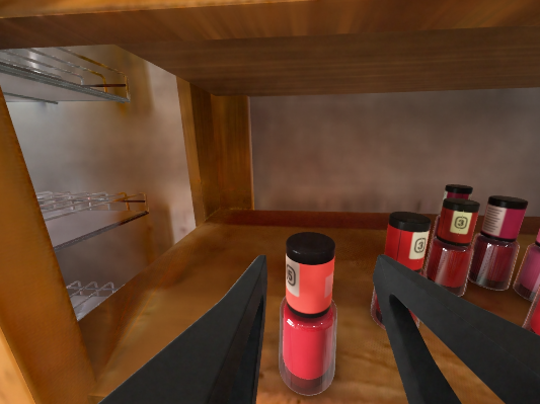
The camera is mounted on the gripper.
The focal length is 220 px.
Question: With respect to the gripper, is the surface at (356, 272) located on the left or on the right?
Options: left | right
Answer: right

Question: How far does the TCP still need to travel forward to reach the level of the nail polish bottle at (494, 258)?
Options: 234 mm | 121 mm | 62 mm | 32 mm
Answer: 62 mm

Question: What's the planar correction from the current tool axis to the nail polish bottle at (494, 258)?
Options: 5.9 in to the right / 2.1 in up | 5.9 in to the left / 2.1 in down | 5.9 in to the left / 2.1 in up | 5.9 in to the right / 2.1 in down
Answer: 5.9 in to the right / 2.1 in down

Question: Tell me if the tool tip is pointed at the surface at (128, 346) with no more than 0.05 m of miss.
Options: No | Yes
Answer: No

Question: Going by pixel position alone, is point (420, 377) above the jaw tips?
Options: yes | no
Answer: no

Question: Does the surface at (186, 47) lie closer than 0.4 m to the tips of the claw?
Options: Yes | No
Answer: Yes

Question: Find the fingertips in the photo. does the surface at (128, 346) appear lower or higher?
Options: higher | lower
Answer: lower

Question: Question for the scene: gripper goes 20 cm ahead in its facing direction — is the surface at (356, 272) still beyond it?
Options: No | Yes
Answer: No

